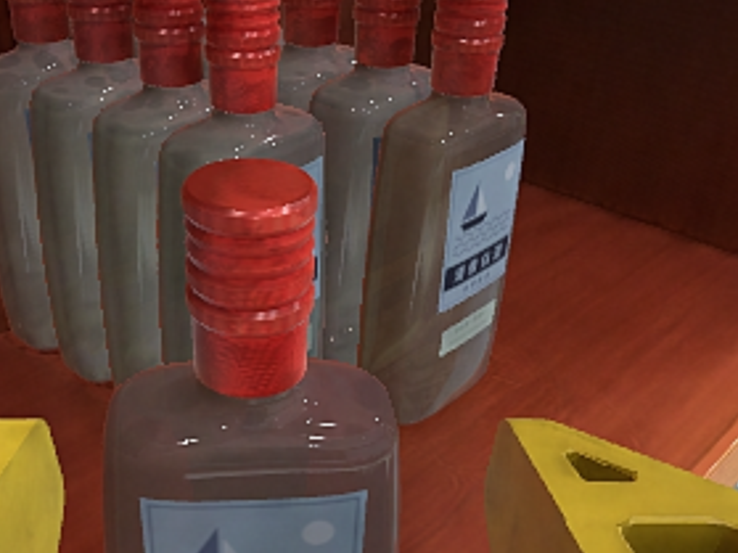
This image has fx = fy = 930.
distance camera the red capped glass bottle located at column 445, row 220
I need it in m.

0.310

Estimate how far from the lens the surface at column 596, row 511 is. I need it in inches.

3.1

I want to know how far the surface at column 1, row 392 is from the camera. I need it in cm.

35.3

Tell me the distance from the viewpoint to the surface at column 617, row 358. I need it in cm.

40.4

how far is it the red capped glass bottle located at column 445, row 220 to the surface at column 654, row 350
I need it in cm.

15.0

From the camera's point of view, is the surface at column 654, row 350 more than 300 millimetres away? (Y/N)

Y

